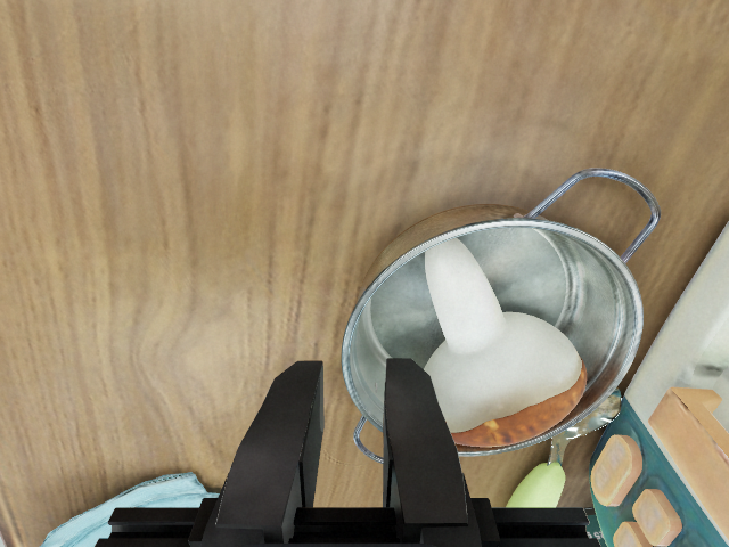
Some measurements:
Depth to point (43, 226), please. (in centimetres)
Maybe 15.0 cm.
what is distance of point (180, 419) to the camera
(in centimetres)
Estimated at 19.8 cm.
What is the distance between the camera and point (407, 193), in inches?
Depth: 5.8 in.
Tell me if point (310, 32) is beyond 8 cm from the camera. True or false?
true
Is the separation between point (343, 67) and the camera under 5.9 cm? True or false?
false
